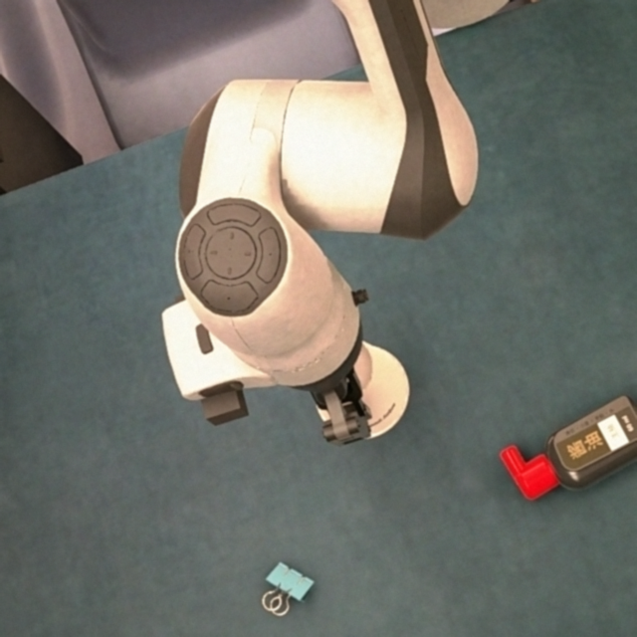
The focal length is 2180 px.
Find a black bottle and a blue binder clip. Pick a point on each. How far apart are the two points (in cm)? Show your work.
Black bottle: at (575, 450), depth ≈ 166.4 cm
Blue binder clip: at (300, 589), depth ≈ 170.3 cm
Difference across the image ≈ 23.8 cm
Depth difference = 170.3 − 166.4 = 3.9 cm
Distance = √(difference across the image² + depth difference²) = √(23.8² + 3.9²) = 24.1 cm
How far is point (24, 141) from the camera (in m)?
2.017
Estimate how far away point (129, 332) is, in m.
1.802
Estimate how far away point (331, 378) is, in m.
1.498
